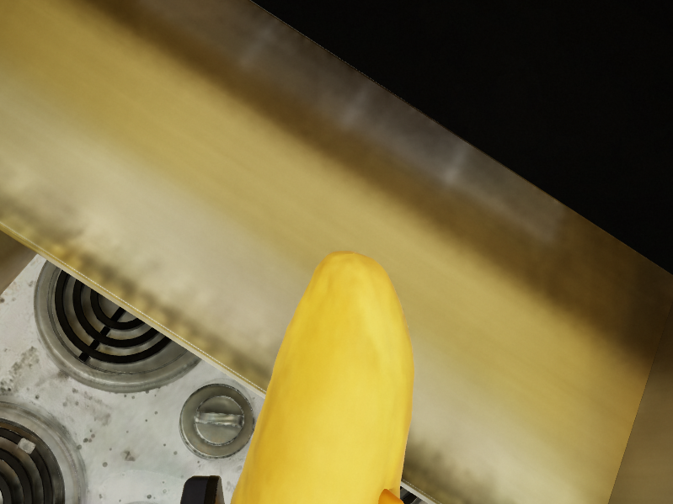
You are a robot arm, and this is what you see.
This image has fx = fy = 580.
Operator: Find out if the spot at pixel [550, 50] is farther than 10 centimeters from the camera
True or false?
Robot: true
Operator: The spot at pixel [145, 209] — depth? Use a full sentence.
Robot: The spot at pixel [145, 209] has a depth from the camera of 19.7 centimeters.
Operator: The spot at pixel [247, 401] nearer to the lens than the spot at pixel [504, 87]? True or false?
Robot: false
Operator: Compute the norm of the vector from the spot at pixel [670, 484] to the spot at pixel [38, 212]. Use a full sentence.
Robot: As the crow flies, the spot at pixel [670, 484] to the spot at pixel [38, 212] is 22.1 centimeters.
